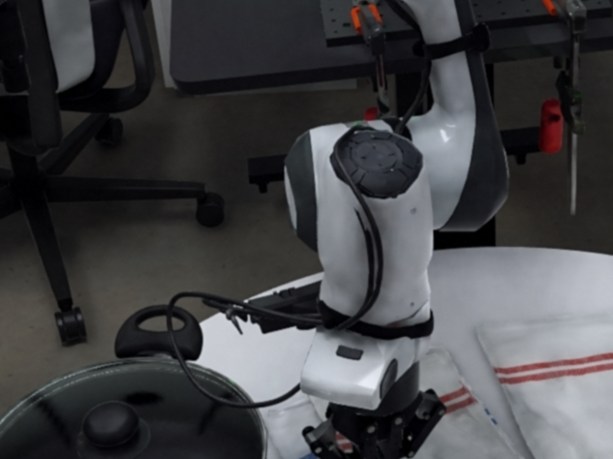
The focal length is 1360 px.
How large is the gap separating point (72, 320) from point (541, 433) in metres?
1.370

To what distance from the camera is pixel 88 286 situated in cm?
263.3

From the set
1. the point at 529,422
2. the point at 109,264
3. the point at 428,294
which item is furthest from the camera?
the point at 109,264

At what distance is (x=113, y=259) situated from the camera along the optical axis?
106.16 inches

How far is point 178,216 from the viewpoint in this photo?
9.176 ft

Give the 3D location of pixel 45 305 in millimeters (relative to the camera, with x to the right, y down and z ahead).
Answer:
(-494, 144, 2595)

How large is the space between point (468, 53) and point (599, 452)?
0.404m

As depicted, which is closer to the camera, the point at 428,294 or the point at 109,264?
the point at 428,294

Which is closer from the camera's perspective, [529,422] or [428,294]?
[428,294]

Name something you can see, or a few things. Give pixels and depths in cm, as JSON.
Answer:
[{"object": "white towel", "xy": [584, 407], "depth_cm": 128.1}]

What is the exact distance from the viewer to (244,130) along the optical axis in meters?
3.045

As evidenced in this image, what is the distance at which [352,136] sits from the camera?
1.028m

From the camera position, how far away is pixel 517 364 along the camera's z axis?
4.382 ft

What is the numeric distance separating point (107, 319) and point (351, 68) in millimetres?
1270

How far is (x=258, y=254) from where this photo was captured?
8.775ft

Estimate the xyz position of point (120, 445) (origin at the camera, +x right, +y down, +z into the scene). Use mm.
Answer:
(-149, 174, 1104)

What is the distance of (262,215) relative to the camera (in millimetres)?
2778

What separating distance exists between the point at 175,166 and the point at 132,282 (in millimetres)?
399
